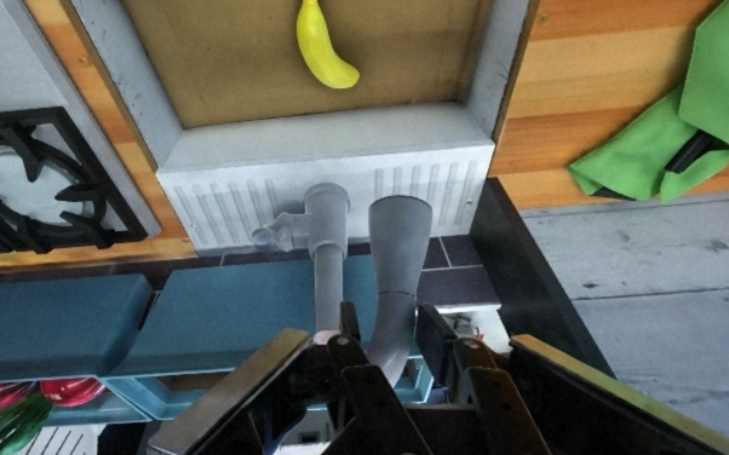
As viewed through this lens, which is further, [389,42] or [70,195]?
[389,42]

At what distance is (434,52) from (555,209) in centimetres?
21.3

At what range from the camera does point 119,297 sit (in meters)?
0.299

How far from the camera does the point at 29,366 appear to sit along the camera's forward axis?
23.9 cm

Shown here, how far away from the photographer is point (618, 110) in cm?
32.1

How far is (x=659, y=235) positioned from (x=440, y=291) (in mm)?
223

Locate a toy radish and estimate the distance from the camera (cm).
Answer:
(30, 427), 24.9 cm

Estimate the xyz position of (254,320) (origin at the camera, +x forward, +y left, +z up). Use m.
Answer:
(0.278, 0.097, -0.082)

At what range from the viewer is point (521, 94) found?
0.980ft

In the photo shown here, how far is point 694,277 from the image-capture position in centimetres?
32.6

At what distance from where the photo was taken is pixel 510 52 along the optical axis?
0.959 ft

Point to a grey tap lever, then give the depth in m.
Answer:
(259, 237), 0.250 m

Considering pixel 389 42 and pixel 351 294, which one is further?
pixel 389 42

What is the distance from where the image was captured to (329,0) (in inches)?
12.00

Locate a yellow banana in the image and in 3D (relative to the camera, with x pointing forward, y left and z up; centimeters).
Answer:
(320, 57), at (30.8, 4.3, 15.4)

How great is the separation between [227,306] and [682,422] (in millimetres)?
288

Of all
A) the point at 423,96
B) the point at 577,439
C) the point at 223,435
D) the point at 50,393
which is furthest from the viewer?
the point at 423,96

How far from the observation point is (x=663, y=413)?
0.093 metres

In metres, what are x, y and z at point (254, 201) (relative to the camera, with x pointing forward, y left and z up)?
(0.339, 0.117, 0.027)

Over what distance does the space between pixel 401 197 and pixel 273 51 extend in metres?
0.239
